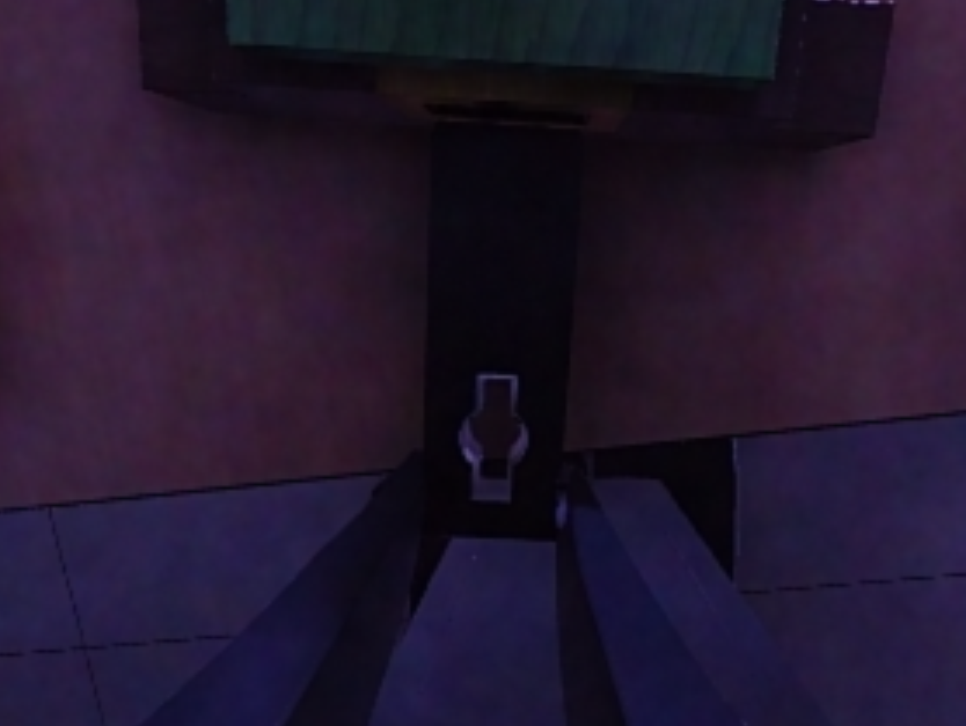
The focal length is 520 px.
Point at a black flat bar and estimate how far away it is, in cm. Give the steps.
Pixel: (477, 269)
Opposite edges: (490, 537), (508, 125)
Size in the image = √((508 - 490)² + (537 - 125)²) = 412 px
Physical size ≈ 7.5 cm
Distance from the camera = focal length · physical size / size in the image = 520 · 7.5 / 412 = 9.5 cm
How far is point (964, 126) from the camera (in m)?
0.12
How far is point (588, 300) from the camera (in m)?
0.13
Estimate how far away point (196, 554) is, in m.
0.95
